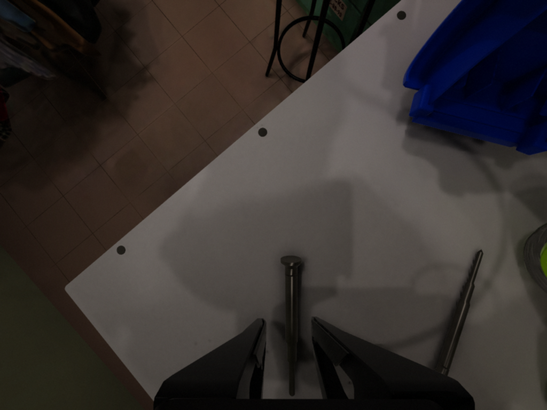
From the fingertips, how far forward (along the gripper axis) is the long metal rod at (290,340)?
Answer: About 1.0 centimeters
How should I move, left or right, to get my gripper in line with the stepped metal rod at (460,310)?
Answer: Right
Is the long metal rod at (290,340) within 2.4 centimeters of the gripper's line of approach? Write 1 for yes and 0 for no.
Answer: 1
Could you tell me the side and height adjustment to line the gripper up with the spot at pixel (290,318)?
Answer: 0.2 centimeters right, 0.2 centimeters up
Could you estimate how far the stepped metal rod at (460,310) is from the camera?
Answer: About 12.7 centimeters
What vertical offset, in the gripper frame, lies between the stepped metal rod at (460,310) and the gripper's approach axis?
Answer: 0.6 centimeters up
